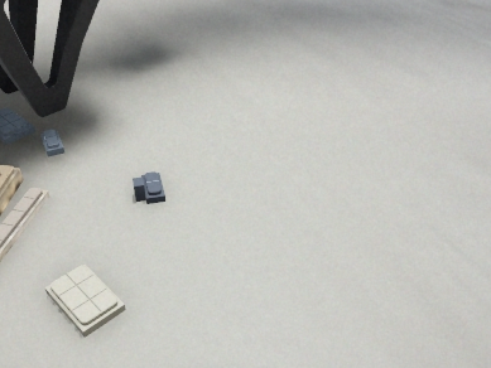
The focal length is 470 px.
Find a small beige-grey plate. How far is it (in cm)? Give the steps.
Position in the image: (91, 315)
Endpoints: (65, 315), (103, 283)
Size in pixels = √((103 − 65)² + (315 − 283)²) = 50 px
Physical size ≈ 1.6 cm
Distance from the camera = focal length × physical size / size in pixels = 470 × 1.6 / 50 = 15.0 cm
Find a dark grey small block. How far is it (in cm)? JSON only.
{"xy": [147, 183], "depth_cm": 19.3}
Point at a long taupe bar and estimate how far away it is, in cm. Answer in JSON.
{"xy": [4, 240], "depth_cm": 17.2}
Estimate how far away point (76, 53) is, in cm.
21.4
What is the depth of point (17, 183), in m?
0.197
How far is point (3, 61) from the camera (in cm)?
19.1
